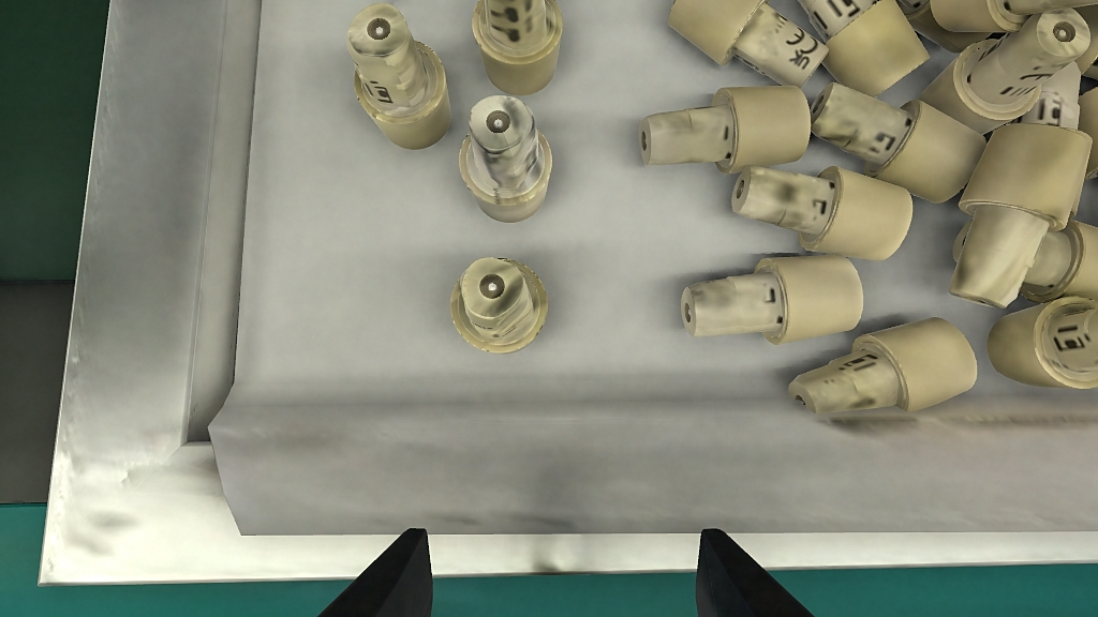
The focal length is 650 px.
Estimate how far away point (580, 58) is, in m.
0.181
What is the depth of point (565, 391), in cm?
16.2
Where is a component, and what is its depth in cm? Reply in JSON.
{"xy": [784, 299], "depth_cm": 15.1}
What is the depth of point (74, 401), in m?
0.149
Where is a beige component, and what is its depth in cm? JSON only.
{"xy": [1042, 164], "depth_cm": 14.1}
